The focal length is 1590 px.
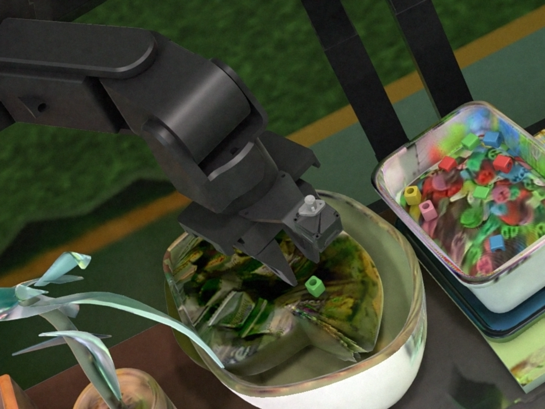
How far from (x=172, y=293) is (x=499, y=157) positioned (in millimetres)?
288

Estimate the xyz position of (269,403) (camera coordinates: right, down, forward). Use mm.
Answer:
(-2, 151, 1203)

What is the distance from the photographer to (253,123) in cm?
115.8

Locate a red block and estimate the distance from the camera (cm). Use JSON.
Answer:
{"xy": [501, 163], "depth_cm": 128.2}

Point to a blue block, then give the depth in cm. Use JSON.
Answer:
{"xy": [487, 139], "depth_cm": 130.4}

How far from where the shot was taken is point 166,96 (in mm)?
1124

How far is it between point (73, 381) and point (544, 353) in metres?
0.426

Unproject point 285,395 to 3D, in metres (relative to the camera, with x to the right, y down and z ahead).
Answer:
(0.010, 0.143, 1.186)

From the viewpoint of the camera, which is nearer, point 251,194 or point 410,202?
point 251,194

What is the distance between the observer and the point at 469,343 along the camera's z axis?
126.2 cm

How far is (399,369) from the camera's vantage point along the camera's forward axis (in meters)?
1.192

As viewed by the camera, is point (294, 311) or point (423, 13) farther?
point (423, 13)

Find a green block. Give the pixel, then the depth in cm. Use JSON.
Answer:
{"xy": [316, 283], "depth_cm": 126.0}

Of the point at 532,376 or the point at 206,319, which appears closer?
the point at 532,376

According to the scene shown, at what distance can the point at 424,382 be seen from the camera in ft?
4.117

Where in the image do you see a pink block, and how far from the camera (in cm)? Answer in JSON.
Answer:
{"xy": [426, 207], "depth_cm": 128.8}

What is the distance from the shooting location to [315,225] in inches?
43.89

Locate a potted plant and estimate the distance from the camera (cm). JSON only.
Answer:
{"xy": [115, 391], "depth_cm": 109.1}

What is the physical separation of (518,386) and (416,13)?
0.743 m

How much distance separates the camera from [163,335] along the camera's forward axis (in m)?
1.391

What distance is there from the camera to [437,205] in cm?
129.1

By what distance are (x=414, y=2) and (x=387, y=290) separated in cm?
63.8
